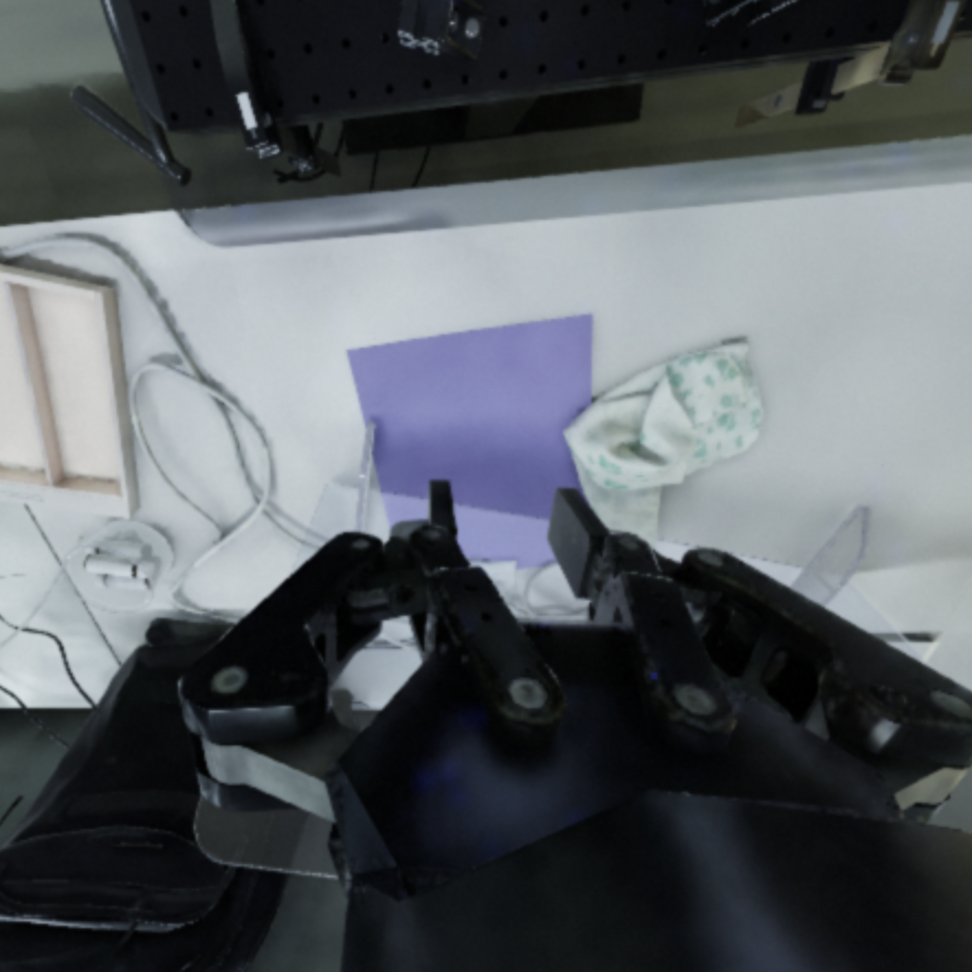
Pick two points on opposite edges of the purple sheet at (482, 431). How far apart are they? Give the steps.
True span ≈ 22.4 cm
Edge pixels: (469, 329), (493, 509)
Span in the image = √((493 - 469)² + (509 - 329)²) = 182 px
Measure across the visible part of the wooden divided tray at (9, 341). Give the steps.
True span ≈ 28.1 cm
Edge pixels: (5, 266), (32, 505)
Span in the image = √((32 - 5)² + (505 - 266)²) = 241 px
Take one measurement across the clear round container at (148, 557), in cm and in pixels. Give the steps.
True span ≈ 13.4 cm
Edge pixels: (84, 602), (156, 531)
Span in the image = √((156 - 84)² + (602 - 531)²) = 101 px
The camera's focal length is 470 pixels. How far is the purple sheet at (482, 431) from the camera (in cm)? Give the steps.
Distance from the camera = focal length · true span / span in the image = 470 · 22.4 / 182 = 57.8 cm
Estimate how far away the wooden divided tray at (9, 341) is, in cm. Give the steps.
Distance from the camera = focal length · true span / span in the image = 470 · 28.1 / 241 = 54.8 cm
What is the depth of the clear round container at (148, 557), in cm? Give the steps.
Distance from the camera = focal length · true span / span in the image = 470 · 13.4 / 101 = 62.4 cm
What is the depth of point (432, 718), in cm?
7.6
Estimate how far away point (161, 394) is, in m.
0.56
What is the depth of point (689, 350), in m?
0.50
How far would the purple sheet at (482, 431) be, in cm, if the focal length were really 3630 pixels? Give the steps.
Distance from the camera = focal length · true span / span in the image = 3630 · 22.4 / 182 = 446.8 cm
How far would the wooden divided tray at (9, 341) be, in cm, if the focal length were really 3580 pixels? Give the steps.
Distance from the camera = focal length · true span / span in the image = 3580 · 28.1 / 241 = 417.4 cm
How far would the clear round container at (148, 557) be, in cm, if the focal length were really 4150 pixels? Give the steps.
Distance from the camera = focal length · true span / span in the image = 4150 · 13.4 / 101 = 550.6 cm
